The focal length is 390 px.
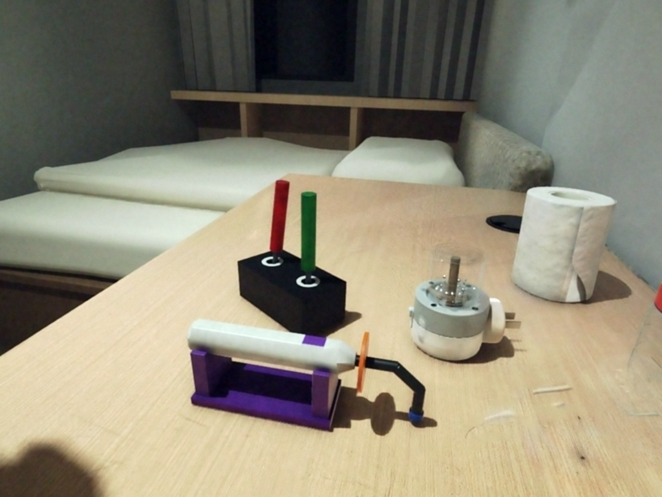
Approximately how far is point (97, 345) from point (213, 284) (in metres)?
0.121

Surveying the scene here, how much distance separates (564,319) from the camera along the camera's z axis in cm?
36.0

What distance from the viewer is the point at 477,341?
296 mm

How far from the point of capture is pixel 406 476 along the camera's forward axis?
21.1 cm

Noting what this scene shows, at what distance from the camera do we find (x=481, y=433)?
0.785 feet

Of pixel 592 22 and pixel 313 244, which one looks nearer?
pixel 313 244

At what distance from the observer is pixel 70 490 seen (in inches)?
7.84

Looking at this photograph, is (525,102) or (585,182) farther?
(525,102)

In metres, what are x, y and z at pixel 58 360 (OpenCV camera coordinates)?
(-0.202, 0.083, 0.288)

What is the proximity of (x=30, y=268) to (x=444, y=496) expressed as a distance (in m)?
1.476

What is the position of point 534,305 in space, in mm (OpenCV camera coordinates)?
(201, 56, 382)

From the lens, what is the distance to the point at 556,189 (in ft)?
1.338

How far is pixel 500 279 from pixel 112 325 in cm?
38.9

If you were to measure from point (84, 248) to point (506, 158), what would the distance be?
1.182 m

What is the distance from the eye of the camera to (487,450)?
8.99 inches

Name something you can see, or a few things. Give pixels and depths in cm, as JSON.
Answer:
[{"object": "black round disc", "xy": [514, 224], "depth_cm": 58.7}, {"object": "cradle", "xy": [275, 393], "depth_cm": 25.6}, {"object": "white paper roll", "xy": [554, 247], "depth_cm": 37.4}]

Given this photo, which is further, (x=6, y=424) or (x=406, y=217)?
(x=406, y=217)

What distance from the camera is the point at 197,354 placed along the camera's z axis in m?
0.239
